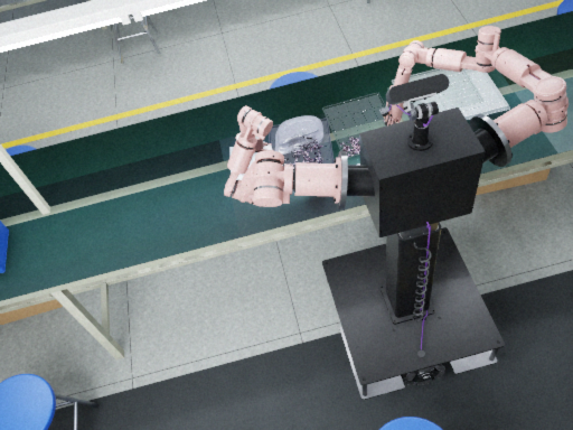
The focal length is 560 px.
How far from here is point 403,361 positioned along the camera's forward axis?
84.23 inches

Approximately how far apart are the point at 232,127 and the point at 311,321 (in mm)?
973

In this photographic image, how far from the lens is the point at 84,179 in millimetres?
2319

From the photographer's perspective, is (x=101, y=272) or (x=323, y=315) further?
(x=323, y=315)

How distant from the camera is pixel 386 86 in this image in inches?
94.62

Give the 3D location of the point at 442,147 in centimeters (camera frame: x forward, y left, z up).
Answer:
(150.7, -41.7, 18.1)

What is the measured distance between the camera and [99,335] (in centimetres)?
244.5

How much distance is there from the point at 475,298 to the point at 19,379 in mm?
1804

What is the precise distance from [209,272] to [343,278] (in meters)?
0.80

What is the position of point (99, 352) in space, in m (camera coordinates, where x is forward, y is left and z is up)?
(2.696, 0.896, -0.656)

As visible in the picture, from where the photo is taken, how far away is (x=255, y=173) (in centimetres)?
158.2

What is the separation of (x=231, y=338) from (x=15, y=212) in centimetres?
108.8

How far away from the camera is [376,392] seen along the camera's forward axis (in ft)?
7.39

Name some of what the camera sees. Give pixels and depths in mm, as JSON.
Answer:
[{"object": "translucent plastic bag", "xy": [311, 131], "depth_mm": 2219}, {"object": "translucent tray", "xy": [327, 153], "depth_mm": 2222}]

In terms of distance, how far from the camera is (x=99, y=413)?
251.6 centimetres

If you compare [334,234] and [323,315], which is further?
[334,234]

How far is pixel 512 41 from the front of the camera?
2.46 m

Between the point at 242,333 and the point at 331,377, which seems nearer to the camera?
the point at 331,377
